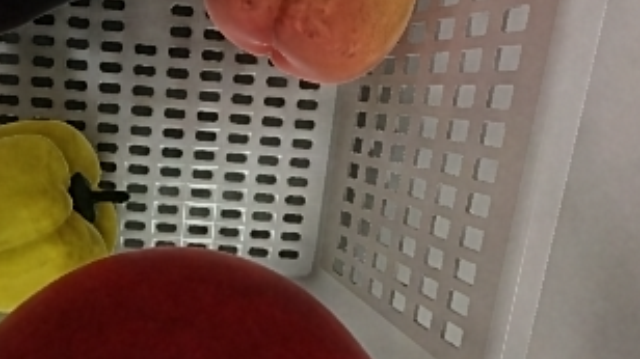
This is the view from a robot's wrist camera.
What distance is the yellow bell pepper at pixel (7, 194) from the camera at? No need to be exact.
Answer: approx. 0.14 m
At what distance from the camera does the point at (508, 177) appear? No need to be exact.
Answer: approx. 0.17 m
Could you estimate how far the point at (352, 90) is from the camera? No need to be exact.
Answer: approx. 0.24 m
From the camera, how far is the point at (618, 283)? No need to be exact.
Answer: approx. 0.31 m
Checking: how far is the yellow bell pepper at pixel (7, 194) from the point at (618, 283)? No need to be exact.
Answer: approx. 0.31 m
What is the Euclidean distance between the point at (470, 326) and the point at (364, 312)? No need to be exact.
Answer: approx. 0.06 m
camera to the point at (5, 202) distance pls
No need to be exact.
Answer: approx. 0.14 m
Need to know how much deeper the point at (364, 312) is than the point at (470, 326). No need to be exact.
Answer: approx. 0.05 m
